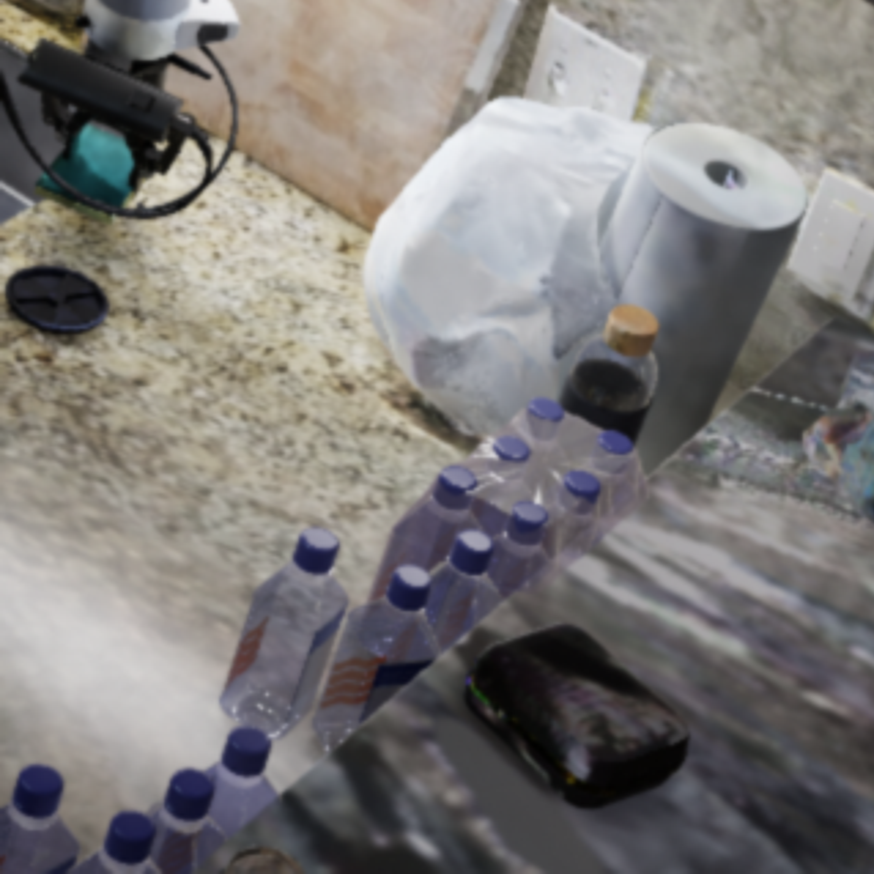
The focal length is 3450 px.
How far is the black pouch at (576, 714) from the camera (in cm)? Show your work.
Actual span ≈ 15.7 cm
Endpoints: (498, 641), (654, 788)
Span in the image = √((654 − 498)² + (788 − 641)²) = 214 px
Distance = focal length × actual span / span in the image = 3450 × 15.7 / 214 = 253.1 cm
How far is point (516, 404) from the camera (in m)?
3.017
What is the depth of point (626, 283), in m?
2.970
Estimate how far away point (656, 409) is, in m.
3.019
